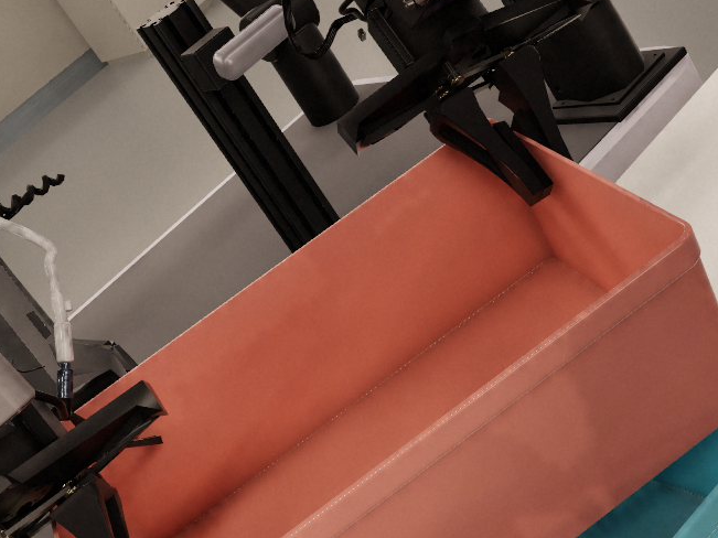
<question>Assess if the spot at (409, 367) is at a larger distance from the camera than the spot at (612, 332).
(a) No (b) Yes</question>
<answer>b</answer>
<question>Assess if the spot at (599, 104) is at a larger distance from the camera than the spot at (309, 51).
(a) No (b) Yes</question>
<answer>a</answer>
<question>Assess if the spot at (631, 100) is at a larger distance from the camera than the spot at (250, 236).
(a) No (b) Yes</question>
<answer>a</answer>
